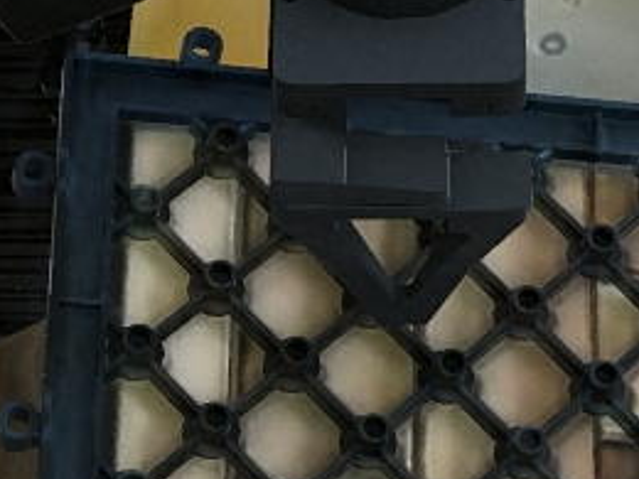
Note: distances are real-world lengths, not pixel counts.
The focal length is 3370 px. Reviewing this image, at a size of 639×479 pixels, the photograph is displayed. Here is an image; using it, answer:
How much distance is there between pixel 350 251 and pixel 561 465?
0.347 ft

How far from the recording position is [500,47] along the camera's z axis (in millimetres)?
862

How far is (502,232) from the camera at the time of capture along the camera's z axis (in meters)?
0.877

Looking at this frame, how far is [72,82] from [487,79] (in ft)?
0.565

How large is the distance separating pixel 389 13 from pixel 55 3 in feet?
0.287

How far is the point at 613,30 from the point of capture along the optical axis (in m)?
1.057

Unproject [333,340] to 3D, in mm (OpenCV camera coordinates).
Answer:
(4, 29, 960)

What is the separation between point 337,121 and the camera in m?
0.875

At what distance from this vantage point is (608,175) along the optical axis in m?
1.000

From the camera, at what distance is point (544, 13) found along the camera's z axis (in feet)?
3.479

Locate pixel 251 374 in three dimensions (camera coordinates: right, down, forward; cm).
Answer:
(-1.9, 3.8, 95.3)

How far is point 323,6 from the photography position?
2.865ft

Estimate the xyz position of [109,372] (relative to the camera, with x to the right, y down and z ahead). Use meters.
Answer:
(-0.058, 0.037, 0.940)

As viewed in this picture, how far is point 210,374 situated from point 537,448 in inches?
3.71

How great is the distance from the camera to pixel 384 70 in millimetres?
858

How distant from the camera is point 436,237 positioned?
97.4cm
